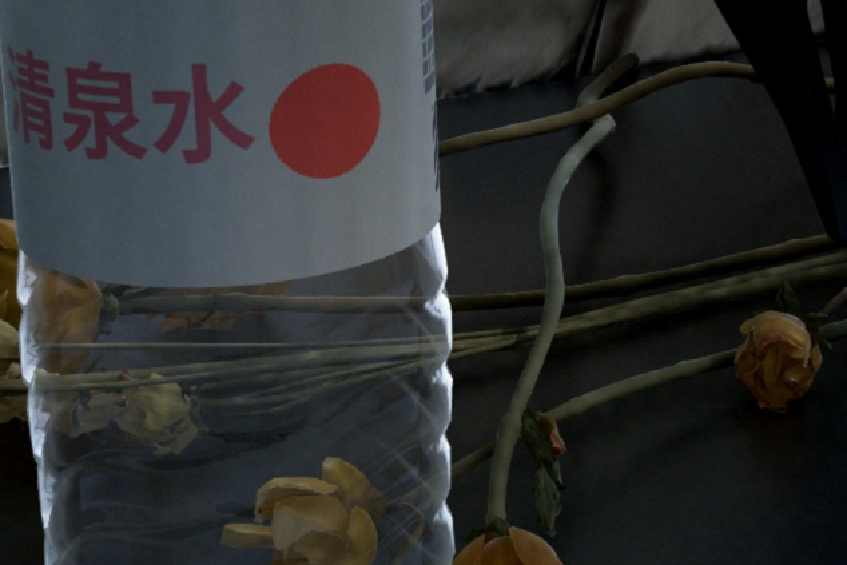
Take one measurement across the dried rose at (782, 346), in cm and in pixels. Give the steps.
True size ≈ 2.4 cm
Opposite edges: (765, 407), (797, 299)
Size in pixels = √((797 − 765)² + (407 − 299)²) = 113 px
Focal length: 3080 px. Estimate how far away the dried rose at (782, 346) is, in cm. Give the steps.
Depth = focal length × true size ÷ size in pixels = 3080 × 2.4 ÷ 113 = 65.4 cm
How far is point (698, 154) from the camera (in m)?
0.834
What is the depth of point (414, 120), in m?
0.442
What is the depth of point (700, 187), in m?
0.804
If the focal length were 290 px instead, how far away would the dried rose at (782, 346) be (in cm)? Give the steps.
Depth = focal length × true size ÷ size in pixels = 290 × 2.4 ÷ 113 = 6.2 cm
